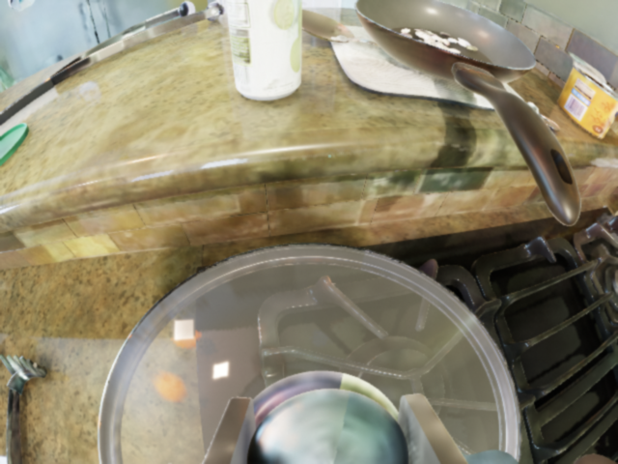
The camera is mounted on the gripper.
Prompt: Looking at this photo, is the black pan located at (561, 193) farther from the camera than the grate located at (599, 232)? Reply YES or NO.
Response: NO

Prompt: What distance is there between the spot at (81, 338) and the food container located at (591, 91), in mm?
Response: It comes to 655 mm.

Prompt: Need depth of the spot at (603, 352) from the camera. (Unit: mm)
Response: It's 231 mm away.

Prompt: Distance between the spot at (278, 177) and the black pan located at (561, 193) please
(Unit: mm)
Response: My estimate is 162 mm.

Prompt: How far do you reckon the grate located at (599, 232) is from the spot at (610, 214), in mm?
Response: I'd say 229 mm.

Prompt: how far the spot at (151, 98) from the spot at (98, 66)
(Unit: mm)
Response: Just about 227 mm.

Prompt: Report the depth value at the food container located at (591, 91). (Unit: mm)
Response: Around 199 mm.

